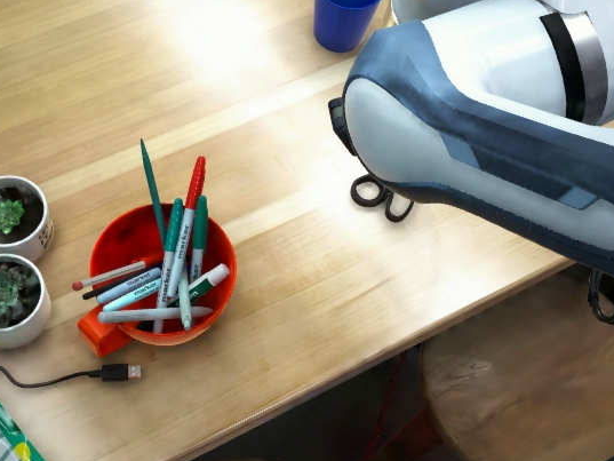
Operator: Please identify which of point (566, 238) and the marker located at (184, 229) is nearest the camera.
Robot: Point (566, 238).
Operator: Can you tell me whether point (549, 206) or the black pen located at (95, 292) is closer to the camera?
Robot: Point (549, 206).
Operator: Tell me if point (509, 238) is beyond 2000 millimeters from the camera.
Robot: No.
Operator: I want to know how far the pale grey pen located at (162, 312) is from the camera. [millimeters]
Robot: ~896 millimeters.
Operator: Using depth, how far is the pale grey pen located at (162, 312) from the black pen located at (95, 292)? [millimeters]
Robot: ~69 millimeters.
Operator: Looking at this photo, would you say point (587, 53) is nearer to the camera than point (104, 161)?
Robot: Yes.
